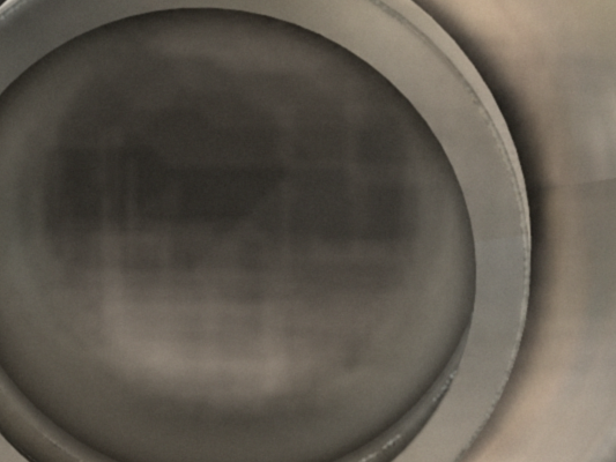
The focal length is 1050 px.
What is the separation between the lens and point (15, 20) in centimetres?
9.5

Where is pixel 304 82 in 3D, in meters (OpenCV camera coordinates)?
(0.000, -0.016, 0.114)

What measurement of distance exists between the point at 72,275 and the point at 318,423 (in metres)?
0.033

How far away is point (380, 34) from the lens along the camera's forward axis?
0.312 feet

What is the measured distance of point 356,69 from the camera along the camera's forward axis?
11.4cm

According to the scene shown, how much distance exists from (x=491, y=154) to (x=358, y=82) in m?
0.022

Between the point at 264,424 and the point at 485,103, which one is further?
the point at 264,424

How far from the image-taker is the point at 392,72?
3.78 inches

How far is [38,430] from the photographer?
119mm

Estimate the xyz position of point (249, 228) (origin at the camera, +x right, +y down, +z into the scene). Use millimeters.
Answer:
(-7, 0, 117)

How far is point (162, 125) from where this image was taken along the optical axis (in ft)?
0.377

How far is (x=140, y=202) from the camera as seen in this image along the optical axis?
0.117 m

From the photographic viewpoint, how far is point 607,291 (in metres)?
0.119

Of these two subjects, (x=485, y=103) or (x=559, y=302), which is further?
(x=559, y=302)

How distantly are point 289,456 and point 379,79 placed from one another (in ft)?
0.148

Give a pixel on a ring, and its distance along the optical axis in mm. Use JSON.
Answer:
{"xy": [433, 64], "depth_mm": 96}

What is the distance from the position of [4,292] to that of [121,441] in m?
0.022
